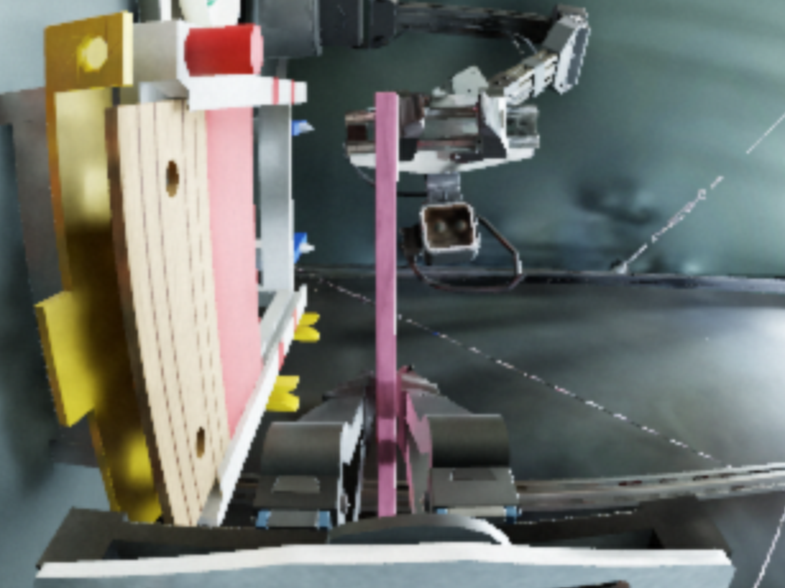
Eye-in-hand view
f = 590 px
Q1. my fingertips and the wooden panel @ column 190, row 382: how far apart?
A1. Measured from the fingertips, the wooden panel @ column 190, row 382 is 0.119m away.

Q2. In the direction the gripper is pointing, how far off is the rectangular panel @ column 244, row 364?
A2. In the pointing direction, the distance still to close between the jaws and the rectangular panel @ column 244, row 364 is 0.168m.

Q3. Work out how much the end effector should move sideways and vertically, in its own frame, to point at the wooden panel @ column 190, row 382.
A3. To line the gripper up with the wooden panel @ column 190, row 382 in its own frame, it should move 0.098m left and 0.030m down.

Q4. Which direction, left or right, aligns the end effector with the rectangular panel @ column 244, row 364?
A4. Relative to the end effector, the rectangular panel @ column 244, row 364 falls on the left.

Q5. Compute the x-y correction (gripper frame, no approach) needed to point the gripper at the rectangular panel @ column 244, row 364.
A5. To line the gripper up with the rectangular panel @ column 244, row 364 in its own frame, it should move 0.098m left and 0.069m down.

